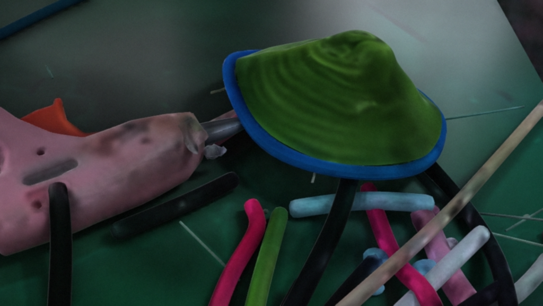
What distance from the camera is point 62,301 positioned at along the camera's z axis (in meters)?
0.23

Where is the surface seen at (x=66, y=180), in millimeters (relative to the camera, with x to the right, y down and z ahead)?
(-81, 11, 265)

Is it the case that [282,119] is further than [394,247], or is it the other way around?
[282,119]

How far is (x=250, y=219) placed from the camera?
0.943 feet

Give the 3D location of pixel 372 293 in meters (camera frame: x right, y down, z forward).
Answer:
(0.038, 0.053, 0.253)

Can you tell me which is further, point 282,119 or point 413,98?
point 413,98

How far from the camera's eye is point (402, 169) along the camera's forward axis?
0.30 meters

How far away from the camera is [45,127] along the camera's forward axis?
0.972 ft

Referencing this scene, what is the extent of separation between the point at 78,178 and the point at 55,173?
12 millimetres

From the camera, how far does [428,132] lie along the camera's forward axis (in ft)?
1.05

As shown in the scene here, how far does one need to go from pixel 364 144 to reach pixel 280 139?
0.04 meters

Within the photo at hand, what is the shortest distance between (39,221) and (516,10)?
0.19 m

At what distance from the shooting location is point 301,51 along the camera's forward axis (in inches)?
12.59

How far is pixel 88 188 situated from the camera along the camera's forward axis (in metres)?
0.27

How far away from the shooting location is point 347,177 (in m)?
0.29

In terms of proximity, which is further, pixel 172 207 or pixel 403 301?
pixel 172 207

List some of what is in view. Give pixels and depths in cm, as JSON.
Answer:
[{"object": "green coiled dome", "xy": [371, 124], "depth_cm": 30.0}, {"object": "black offcut", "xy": [59, 205], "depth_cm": 25.5}, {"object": "long black curved strip", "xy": [511, 299], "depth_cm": 25.3}, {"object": "light blue offcut", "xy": [397, 202], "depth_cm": 29.6}, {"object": "bent pink cylinder", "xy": [234, 268], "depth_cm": 26.5}, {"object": "long wooden skewer", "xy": [374, 282], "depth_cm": 25.5}]

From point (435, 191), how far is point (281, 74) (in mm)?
92
